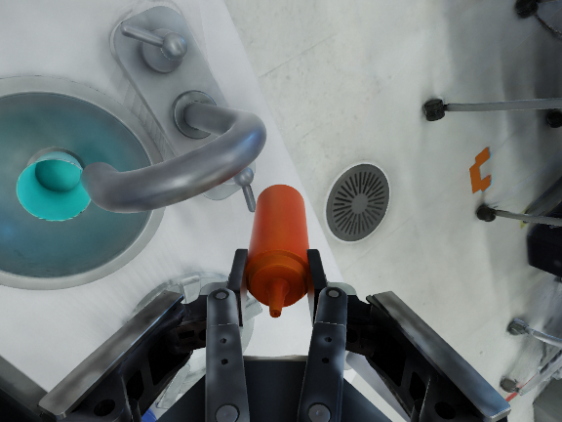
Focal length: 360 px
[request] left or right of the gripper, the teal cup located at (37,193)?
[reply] Left.
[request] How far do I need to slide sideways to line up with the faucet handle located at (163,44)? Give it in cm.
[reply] That's 7.1 cm left.
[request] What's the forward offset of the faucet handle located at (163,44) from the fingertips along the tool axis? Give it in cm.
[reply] It's 8.2 cm.
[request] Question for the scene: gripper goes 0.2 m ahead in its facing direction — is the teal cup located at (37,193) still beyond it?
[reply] No.
